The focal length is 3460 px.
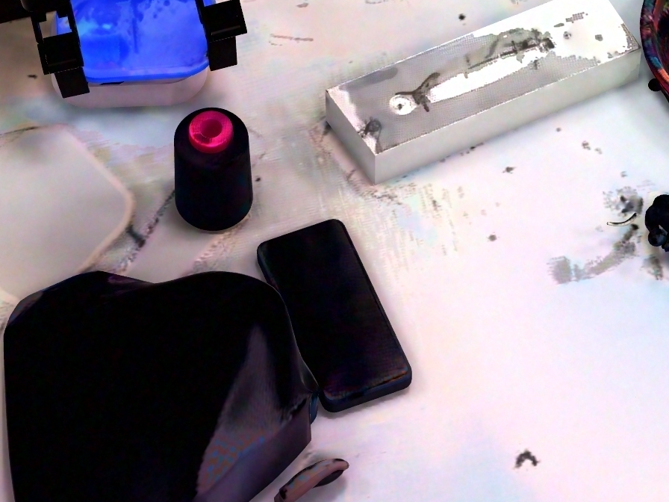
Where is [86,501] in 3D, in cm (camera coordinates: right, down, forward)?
(-18.9, 19.2, 264.9)

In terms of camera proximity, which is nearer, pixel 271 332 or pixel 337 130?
pixel 271 332

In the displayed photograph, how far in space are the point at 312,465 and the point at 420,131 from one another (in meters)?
0.305

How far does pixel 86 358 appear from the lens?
8.959 feet

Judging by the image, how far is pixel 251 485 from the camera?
270.2 cm

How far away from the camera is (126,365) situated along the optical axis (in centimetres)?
269.9

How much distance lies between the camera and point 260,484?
2713mm

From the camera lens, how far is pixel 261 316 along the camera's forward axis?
268.7 centimetres

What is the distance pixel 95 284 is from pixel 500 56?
0.389 meters

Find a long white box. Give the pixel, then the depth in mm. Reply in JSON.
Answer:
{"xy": [444, 115], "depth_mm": 2850}

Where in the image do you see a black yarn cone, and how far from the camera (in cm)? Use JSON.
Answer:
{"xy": [204, 145], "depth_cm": 276.5}

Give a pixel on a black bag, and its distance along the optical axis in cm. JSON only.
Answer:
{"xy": [103, 462], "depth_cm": 266.2}

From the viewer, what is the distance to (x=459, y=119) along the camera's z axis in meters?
2.848

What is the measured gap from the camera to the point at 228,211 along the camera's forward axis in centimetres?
282.5

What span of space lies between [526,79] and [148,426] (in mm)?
458

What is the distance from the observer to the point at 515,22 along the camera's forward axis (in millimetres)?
2897

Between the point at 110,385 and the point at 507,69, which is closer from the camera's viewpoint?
the point at 110,385

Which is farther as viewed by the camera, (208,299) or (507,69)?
(507,69)

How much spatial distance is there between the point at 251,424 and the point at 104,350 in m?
0.144

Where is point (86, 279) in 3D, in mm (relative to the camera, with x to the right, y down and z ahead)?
(-201, 23, 2815)
